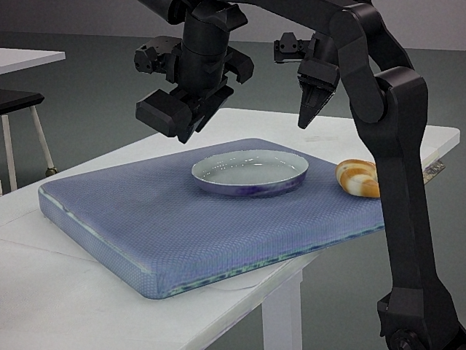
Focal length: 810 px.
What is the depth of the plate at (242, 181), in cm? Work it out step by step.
Actual size ≈ 18.3 cm
Edges: (192, 173), (306, 173)
Size in pixels = 306 - 192 = 114 px
Depth = focal length · actual size / size in pixels = 810 · 18.3 / 114 = 130.0 cm
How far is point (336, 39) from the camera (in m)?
0.845
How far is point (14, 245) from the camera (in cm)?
120.2
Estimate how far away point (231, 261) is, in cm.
104.1
